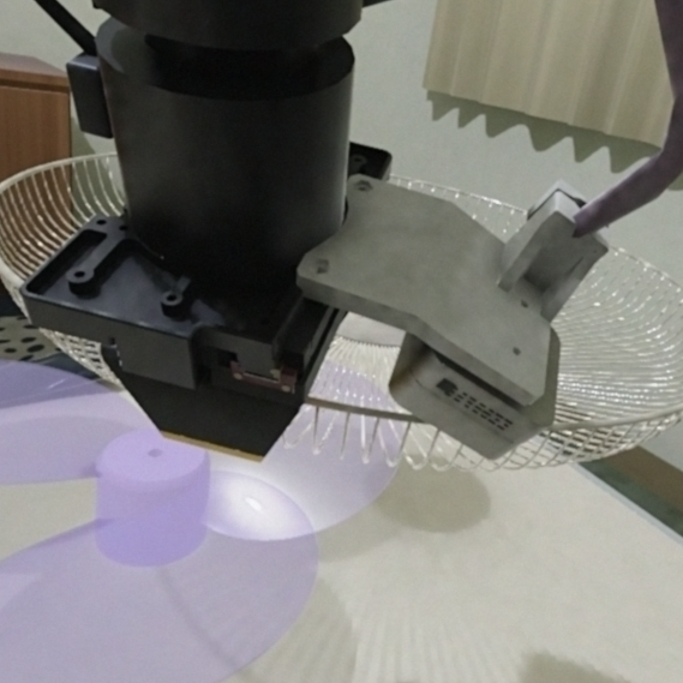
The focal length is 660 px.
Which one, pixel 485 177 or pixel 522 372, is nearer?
pixel 522 372

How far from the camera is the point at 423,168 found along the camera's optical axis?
211.7 cm

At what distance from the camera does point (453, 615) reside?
1.383 ft

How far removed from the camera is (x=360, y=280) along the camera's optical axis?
0.17 m

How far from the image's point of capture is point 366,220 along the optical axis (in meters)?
0.18

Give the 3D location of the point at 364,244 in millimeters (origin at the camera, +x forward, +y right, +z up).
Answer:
(176, 7, 26)

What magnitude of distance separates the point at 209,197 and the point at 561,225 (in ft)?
0.30

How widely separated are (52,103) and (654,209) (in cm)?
159.5

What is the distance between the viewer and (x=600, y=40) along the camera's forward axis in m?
1.45

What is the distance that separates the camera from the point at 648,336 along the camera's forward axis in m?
1.53

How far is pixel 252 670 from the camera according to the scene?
0.37m

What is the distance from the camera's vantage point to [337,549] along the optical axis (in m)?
0.47

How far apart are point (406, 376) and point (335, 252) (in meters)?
0.04

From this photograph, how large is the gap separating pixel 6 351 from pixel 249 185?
5.838 feet

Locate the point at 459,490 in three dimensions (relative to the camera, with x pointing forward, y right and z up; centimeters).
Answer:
(54.9, 10.1, -12.5)
